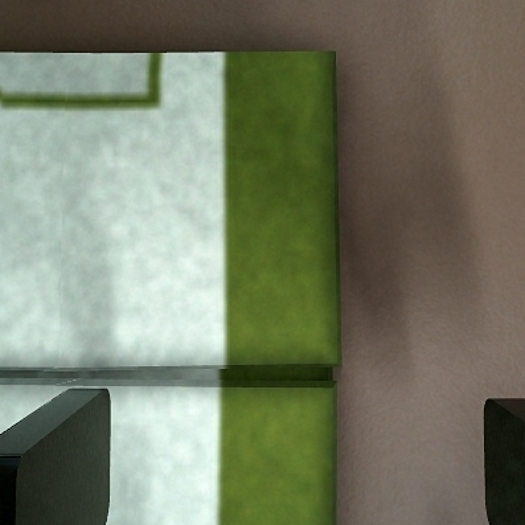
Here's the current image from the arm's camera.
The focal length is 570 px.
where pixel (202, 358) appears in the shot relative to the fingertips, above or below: Above
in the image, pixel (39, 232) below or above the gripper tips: Above
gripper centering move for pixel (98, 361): Left by 47 mm, up by 11 mm
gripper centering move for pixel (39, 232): Left by 62 mm, up by 42 mm
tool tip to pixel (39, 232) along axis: 29 mm
